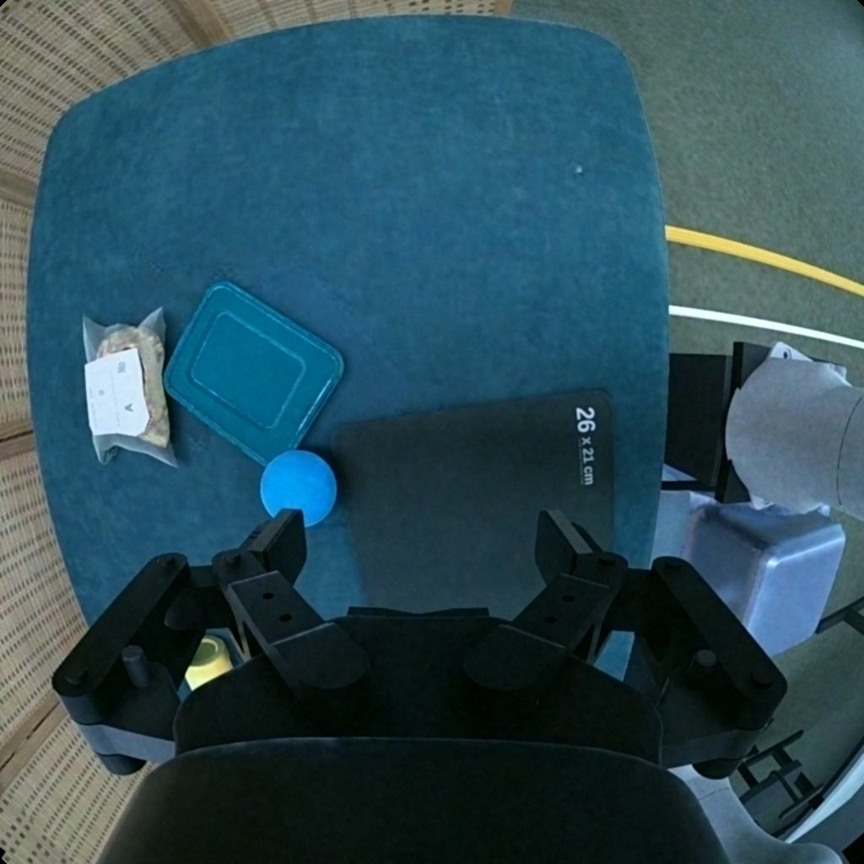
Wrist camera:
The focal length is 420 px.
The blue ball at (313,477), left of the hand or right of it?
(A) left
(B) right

A

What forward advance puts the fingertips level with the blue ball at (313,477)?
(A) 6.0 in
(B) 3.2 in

A

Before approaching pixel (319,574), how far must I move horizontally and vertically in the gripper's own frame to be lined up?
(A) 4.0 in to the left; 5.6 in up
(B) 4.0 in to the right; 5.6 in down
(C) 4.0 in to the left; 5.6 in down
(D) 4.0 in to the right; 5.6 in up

C

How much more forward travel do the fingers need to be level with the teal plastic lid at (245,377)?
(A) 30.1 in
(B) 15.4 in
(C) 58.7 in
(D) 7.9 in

D

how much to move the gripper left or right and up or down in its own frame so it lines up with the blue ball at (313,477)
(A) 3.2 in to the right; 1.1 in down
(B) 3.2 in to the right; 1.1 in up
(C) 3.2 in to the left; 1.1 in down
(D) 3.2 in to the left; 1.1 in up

C

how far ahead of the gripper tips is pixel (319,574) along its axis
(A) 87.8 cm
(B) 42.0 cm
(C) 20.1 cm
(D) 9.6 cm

C

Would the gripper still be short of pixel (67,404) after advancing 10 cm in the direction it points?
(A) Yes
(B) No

A

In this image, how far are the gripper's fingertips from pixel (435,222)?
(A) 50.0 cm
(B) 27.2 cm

B

